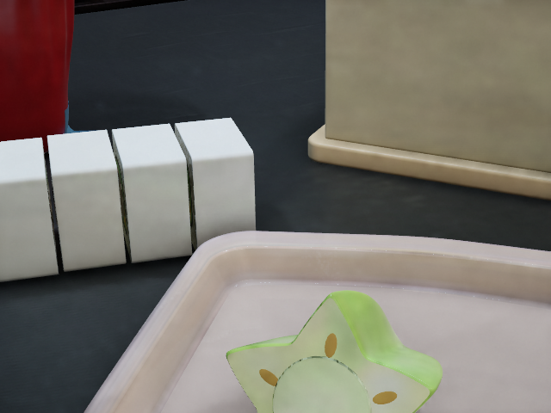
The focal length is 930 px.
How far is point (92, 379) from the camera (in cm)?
26.1
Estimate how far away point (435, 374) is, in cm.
20.5
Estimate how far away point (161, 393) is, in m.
0.248
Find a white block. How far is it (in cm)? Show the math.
Location: (81, 202)
Edges: (80, 132), (93, 267)
Apparent span = √((93 - 80)² + (267 - 132)²) = 136 px
Physical span ≈ 4.9 cm
Distance from the camera = focal length × physical span / apparent span = 930 × 4.9 / 136 = 33.5 cm
